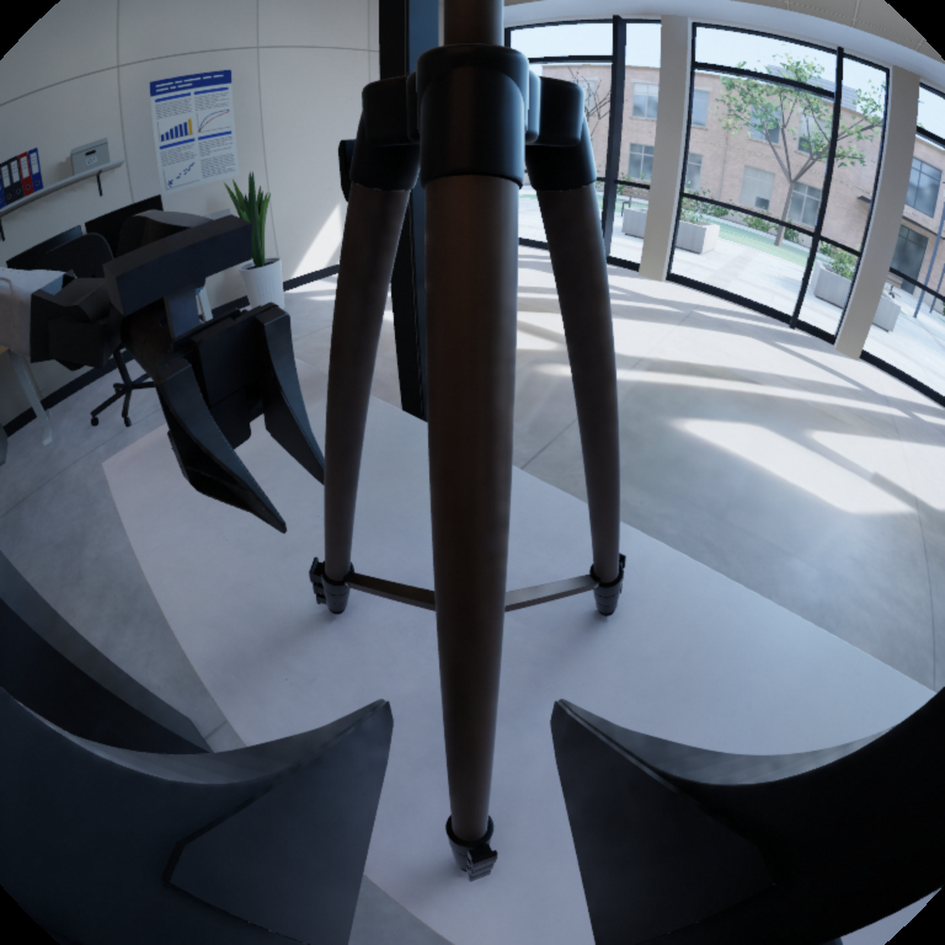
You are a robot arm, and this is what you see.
How far does pixel <510, 631> lie from the point of view of this shot, in inches? No need to be exact. Just the number. 14
How far laterally do the gripper fingers have to travel to be aligned with pixel <439, 697>, in inches? No need to be exact. Just the number. Use signs: + is left. 1
Which direction and how far sideways to align the fingertips with pixel <256, 608>, in inches? No need to be exact. Just the number. Use signs: + is left. 8
Would a 2.4 inches advance of the TCP along its approach vector fall short of pixel <439, 697>? Answer yes or no. yes
You're trying to reach pixel <510, 631>. Move left or right? right
Estimate the distance between the fingertips and the tripod at <500, 126>. In inches, please. No need to be exact. Just the number. 5
Going 16 inches along the direction the fingers point: short of pixel <256, 608> still? Answer yes or no. no
